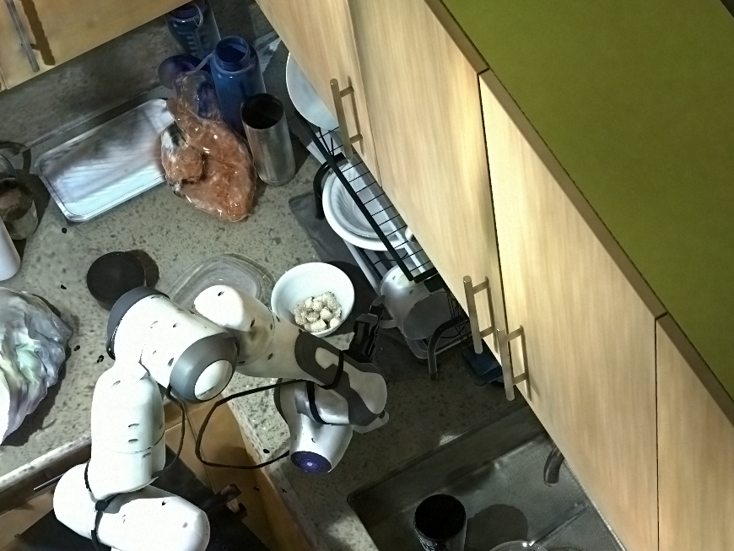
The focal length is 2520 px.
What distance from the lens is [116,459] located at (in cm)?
373.7

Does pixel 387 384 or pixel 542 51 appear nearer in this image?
pixel 542 51

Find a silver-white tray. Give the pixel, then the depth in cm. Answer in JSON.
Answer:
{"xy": [115, 159], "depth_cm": 467.0}

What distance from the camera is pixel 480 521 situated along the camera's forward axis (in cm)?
440.4

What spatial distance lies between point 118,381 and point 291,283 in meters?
0.811

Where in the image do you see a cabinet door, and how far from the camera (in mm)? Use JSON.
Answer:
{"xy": [413, 32], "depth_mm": 3230}

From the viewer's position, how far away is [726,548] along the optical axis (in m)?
3.027

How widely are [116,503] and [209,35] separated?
1.074 metres

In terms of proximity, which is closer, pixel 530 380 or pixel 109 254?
pixel 530 380

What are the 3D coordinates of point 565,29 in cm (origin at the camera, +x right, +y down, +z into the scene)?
(24.1, -29.8, 305.9)

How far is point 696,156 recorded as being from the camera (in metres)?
2.945

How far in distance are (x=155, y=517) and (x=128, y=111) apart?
1125 millimetres

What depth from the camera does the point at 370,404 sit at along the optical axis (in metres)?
3.981

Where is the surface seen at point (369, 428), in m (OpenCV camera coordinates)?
(0.005, 0.254, 4.188)

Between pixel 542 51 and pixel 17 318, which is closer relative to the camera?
pixel 542 51

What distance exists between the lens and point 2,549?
4.302 m

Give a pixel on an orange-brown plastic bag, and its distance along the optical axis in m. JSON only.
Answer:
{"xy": [202, 181], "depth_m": 4.589}

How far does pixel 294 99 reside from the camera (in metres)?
4.218

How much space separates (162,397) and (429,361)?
71.1 cm

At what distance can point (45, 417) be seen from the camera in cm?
442.2
